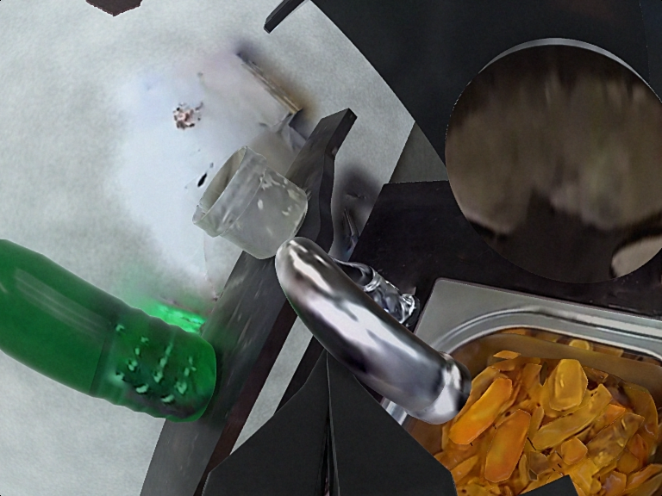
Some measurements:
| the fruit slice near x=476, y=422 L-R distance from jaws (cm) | right by 18 |
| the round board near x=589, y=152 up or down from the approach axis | up |
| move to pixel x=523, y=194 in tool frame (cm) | right by 14 / up by 5 / forward by 10 |
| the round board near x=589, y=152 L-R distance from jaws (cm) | right by 16 |
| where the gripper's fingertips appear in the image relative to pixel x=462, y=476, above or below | above |
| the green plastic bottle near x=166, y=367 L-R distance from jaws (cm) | left by 13 |
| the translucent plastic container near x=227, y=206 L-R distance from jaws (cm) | left by 8 |
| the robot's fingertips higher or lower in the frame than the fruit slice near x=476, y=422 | higher |
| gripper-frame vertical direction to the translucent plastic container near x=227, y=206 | up |
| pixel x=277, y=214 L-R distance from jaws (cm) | left by 5 |
